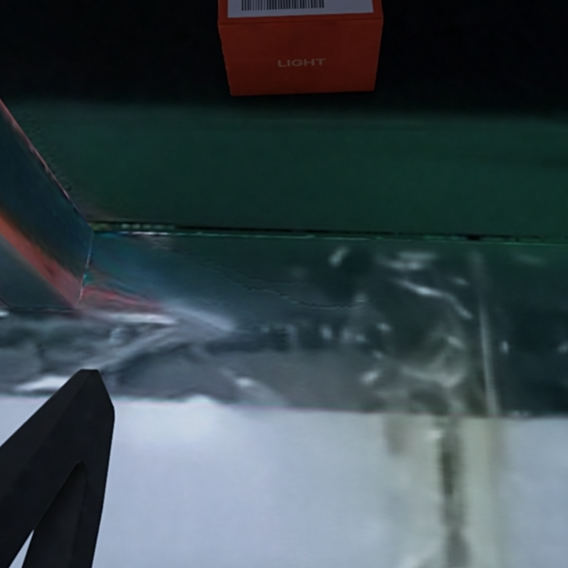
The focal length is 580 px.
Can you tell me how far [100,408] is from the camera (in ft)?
0.336

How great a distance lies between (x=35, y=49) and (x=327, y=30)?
206 mm

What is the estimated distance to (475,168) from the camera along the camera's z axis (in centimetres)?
35.3

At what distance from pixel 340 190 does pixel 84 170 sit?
15.7 cm

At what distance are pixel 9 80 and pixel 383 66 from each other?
24.7cm

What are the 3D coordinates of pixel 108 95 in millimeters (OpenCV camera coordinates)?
(-113, -123, 388)

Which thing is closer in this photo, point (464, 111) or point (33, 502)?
point (33, 502)

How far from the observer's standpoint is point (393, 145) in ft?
1.189

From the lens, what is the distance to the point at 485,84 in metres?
0.379

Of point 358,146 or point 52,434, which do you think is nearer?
point 52,434

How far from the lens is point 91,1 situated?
1.391 feet

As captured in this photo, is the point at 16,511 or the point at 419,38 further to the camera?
the point at 419,38

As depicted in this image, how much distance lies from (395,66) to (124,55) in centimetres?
18.1

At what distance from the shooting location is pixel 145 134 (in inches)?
14.73

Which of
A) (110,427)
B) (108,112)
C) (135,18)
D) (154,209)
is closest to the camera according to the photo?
(110,427)

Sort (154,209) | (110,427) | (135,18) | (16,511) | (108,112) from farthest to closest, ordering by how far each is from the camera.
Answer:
1. (135,18)
2. (108,112)
3. (154,209)
4. (110,427)
5. (16,511)

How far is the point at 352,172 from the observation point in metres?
0.356

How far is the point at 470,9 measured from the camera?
0.407 meters

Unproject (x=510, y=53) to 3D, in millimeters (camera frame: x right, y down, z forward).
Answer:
(153, -155, 389)

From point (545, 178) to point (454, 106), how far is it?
7.4 cm

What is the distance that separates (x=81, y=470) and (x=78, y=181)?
0.296 meters

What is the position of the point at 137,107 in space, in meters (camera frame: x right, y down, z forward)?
(-0.094, -0.113, 0.383)

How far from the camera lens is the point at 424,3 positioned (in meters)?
0.411
